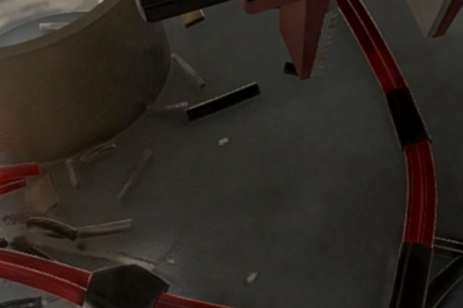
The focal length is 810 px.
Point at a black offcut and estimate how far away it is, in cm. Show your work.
Position in the image: (252, 93)
Opposite edges: (186, 116), (259, 88)
Size in pixels = √((259 − 186)² + (116 − 88)²) = 78 px
Actual size ≈ 2.6 cm
Depth = focal length × actual size ÷ size in pixels = 810 × 2.6 ÷ 78 = 27.0 cm
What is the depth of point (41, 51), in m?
0.233
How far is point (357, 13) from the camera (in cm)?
25.5
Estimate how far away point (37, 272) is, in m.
0.210
